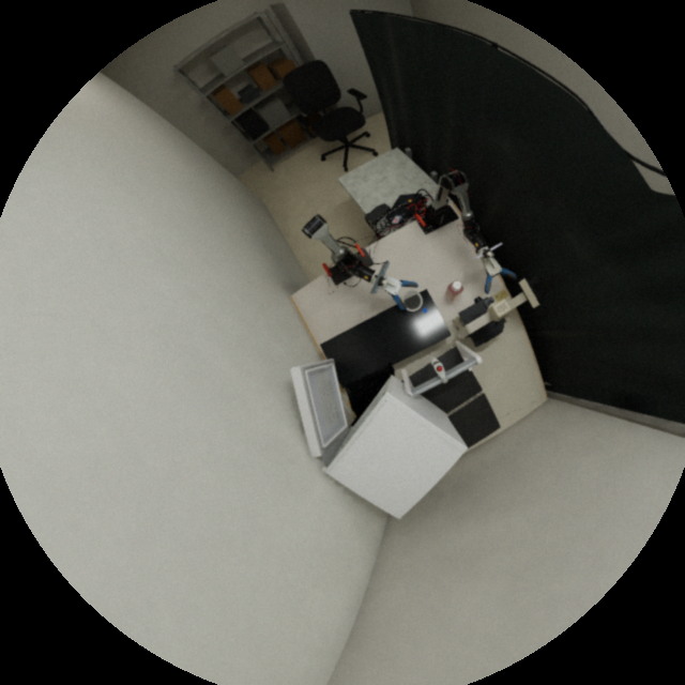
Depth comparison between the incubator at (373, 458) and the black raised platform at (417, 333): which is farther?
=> The black raised platform.
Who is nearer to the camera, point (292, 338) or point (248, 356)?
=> Point (248, 356).
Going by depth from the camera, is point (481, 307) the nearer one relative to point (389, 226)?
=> Yep.
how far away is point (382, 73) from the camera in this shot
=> ~0.855 meters.
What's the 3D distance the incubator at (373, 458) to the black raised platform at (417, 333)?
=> ~0.597 meters.
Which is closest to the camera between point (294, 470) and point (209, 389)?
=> Point (209, 389).
